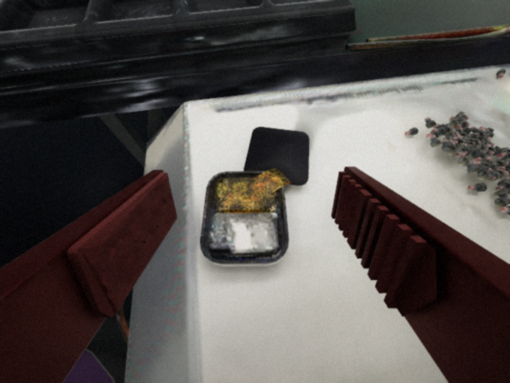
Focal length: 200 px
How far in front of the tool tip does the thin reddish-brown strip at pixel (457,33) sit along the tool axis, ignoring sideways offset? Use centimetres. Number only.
14.4
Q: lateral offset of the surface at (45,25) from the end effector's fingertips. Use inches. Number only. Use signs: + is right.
-6.1
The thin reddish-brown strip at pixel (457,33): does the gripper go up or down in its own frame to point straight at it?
up
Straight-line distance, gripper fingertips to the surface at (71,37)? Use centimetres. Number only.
15.7
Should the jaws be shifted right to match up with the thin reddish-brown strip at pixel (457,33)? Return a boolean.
true
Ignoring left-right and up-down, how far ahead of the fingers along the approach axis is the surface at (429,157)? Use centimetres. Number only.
4.5
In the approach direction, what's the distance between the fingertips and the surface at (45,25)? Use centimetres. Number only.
11.3
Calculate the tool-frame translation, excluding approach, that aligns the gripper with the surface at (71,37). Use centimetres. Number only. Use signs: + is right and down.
[-11.5, -6.9]
